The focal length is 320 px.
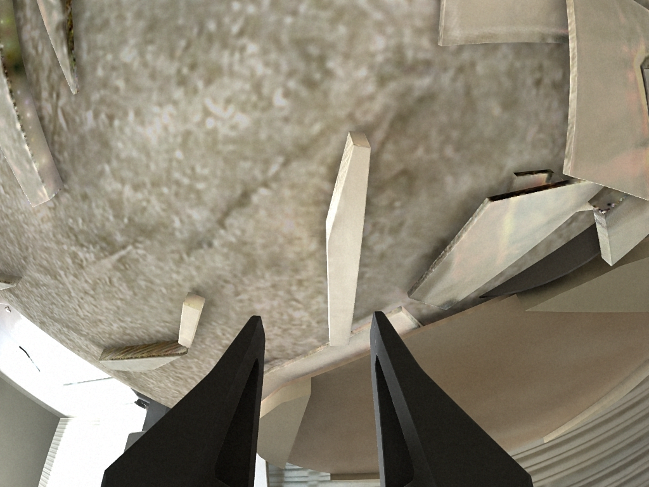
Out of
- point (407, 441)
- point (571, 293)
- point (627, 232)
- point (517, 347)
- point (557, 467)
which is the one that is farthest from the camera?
point (557, 467)

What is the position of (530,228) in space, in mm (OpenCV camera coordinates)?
(100, -7, 133)

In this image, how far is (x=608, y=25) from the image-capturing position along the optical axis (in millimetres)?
66

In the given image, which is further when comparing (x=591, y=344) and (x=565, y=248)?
(x=591, y=344)

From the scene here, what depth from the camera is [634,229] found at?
11.2 cm

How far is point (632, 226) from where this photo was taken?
0.111 meters

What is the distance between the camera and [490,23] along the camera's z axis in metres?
0.083

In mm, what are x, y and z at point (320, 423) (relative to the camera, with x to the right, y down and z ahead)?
(-4, 176, 279)

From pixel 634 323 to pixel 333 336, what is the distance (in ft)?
1.008

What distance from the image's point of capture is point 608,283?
142 millimetres

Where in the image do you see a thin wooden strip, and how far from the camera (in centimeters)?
[346,258], 13.4 centimeters

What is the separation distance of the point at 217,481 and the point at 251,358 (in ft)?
0.137

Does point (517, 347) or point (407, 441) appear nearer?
point (407, 441)

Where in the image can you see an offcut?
(544, 208)

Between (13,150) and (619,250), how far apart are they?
0.309 m

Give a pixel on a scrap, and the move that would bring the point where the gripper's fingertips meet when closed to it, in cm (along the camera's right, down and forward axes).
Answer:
(189, 329), offset (-7.9, 2.3, 6.5)

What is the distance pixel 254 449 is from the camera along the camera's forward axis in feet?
0.305

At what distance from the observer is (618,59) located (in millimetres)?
72

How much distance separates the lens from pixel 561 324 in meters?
0.187

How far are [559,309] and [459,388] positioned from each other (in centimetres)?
12.2
